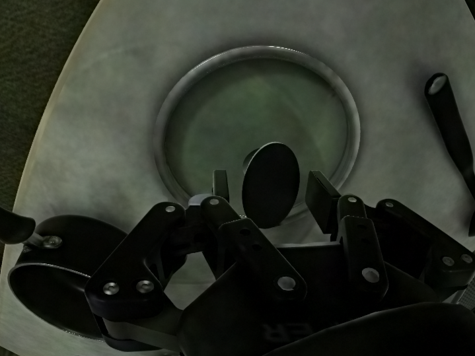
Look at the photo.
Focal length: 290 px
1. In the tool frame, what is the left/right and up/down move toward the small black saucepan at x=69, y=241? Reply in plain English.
The in-plane displacement from the gripper axis to the small black saucepan at x=69, y=241 amounts to 151 mm to the left and 62 mm down.
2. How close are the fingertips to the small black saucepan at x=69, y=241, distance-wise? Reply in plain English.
The small black saucepan at x=69, y=241 lies roughly 164 mm from the fingertips.
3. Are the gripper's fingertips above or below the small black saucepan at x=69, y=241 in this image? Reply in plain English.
The gripper's fingertips appear above the small black saucepan at x=69, y=241 in the image.
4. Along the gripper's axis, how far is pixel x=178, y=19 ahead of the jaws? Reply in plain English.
Moving straight along its axis, the tool tip reaches the level of pixel x=178, y=19 after 29 mm.
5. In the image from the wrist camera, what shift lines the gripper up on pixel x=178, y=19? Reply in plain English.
In the plane perpendicular to the gripper's axis, the tool must move to align with pixel x=178, y=19 by 53 mm to the left and 97 mm up.
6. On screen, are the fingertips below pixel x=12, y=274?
No.
